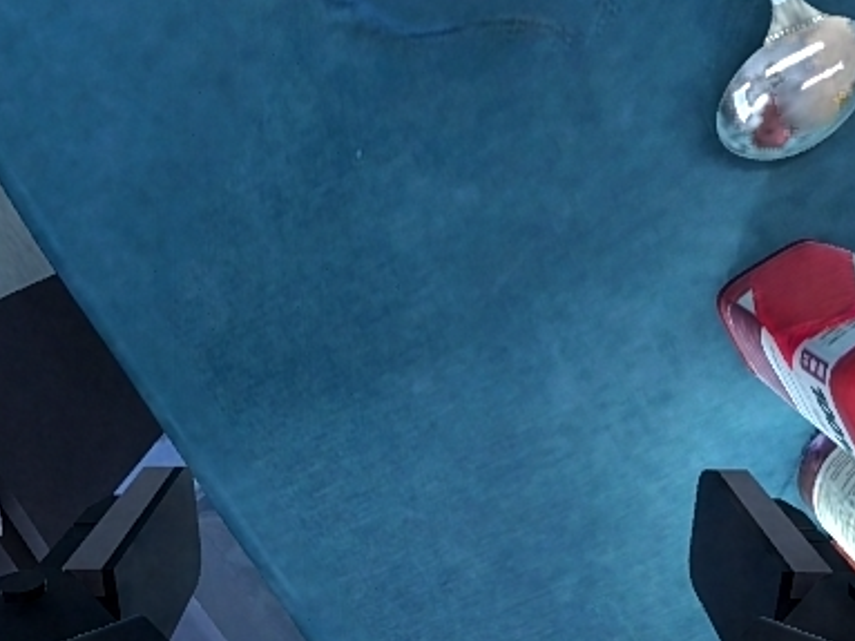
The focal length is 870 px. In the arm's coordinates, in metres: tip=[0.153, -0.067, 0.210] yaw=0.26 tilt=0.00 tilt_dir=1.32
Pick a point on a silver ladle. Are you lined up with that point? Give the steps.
Silver ladle: pixel (809, 90)
Where the gripper would land: (441, 247)
Error right in the image ≈ 0.154 m
Error up in the image ≈ 0.072 m
Image right, in the arm's axes = (cos(yaw), sin(yaw)) = (cos(0.26), sin(0.26)) = (0.966, 0.257)
Image up, in the arm's axes = (-sin(yaw), cos(yaw)) = (-0.257, 0.966)
Move = error right * image right + error up * image up = 0.154 * (0.966, 0.257) + 0.072 * (-0.257, 0.966) = (0.130, 0.109) m
New position = tip + move = (0.153, -0.067) + (0.130, 0.109) = (0.283, 0.042) m
Distance to move = sqrt(0.130^2 + 0.109^2) = 0.170 m
Lined up (within 0.02 m)? 0.170 >= 0.02, so no
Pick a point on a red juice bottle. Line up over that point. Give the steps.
Red juice bottle: pixel (798, 316)
Where the gripper would land: (441, 247)
Error right in the image ≈ 0.145 m
Error up in the image ≈ -0.014 m
Image right, in the arm's axes = (cos(yaw), sin(yaw)) = (cos(0.26), sin(0.26)) = (0.966, 0.257)
Image up, in the arm's axes = (-sin(yaw), cos(yaw)) = (-0.257, 0.966)
Move = error right * image right + error up * image up = 0.145 * (0.966, 0.257) + (-0.014) * (-0.257, 0.966) = (0.144, 0.024) m
New position = tip + move = (0.153, -0.067) + (0.144, 0.024) = (0.297, -0.043) m
Distance to move = sqrt(0.144^2 + 0.024^2) = 0.146 m
Lined up before moving (within 0.02 m)? 0.146 >= 0.02, so no
